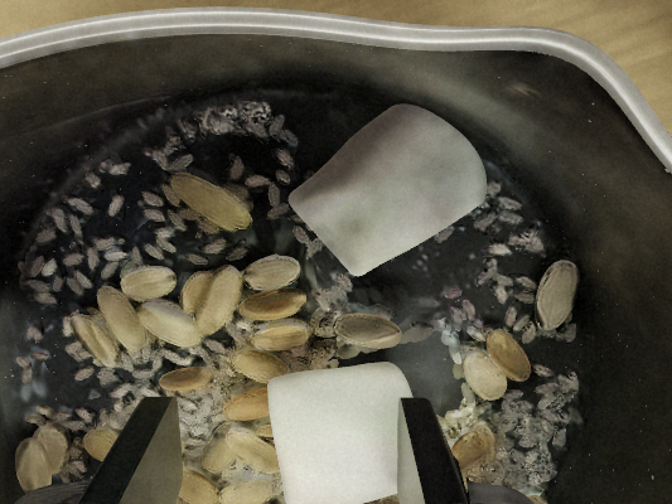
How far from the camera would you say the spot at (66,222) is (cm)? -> Its depth is about 13.5 cm.
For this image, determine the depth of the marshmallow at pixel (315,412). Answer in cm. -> Depth: 12.5 cm.
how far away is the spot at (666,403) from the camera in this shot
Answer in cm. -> Close to 11.5 cm.
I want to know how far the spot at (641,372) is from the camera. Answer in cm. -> Estimated at 12.3 cm.
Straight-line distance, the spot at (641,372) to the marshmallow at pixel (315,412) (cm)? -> 7.0 cm
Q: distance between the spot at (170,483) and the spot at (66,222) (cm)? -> Approximately 6.4 cm.
